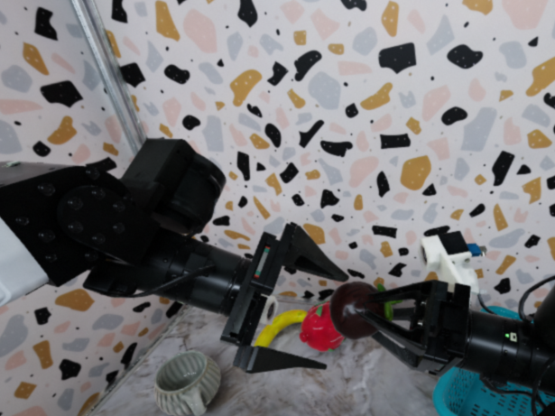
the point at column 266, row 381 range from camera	511 millimeters.
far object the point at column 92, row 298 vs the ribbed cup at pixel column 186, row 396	The point at column 92, row 298.
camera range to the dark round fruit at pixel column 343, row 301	256 millimeters.
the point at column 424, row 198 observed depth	524 millimeters.
